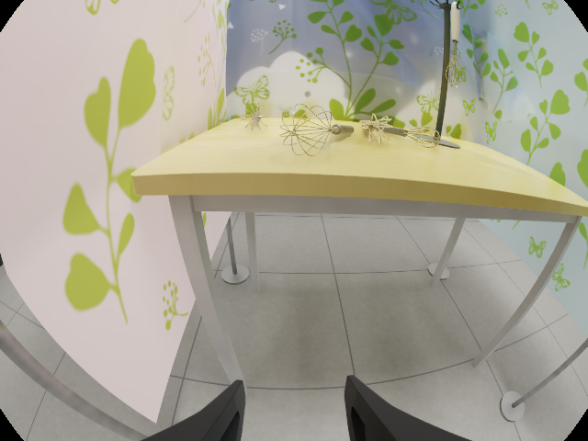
The z-distance from the camera to the dark grey utensil rack at (x=446, y=34) is 0.404 m.
The camera sees the large steel whisk at (x=341, y=129) at a depth of 0.384 m.
The point at (x=327, y=246) appears at a camera distance of 1.394 m.
